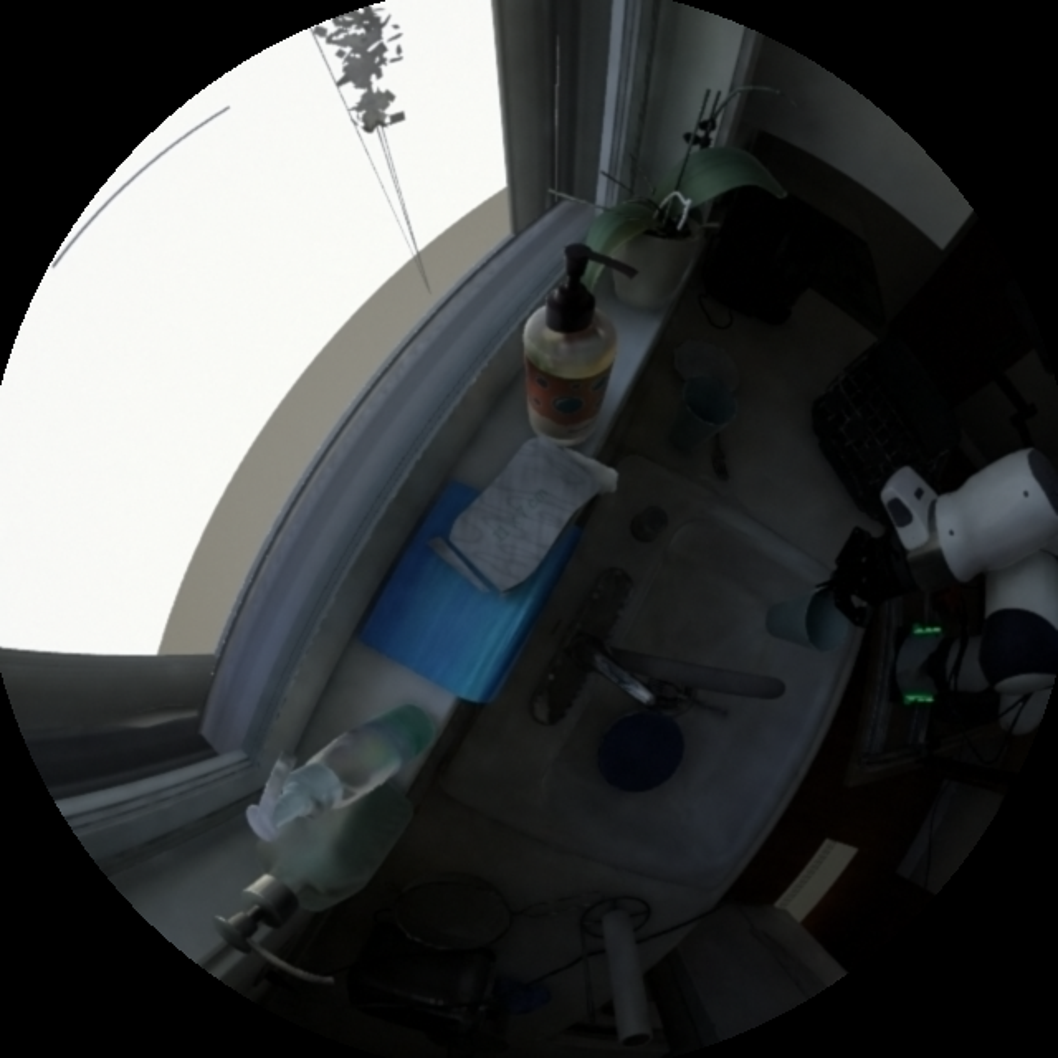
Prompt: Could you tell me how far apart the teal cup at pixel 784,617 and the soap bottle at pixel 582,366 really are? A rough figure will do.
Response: About 0.45 m.

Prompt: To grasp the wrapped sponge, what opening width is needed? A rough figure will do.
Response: About 0.07 m.

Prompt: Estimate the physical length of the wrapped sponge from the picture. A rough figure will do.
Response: About 0.12 m.

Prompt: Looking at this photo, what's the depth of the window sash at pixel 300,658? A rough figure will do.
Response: About 0.23 m.

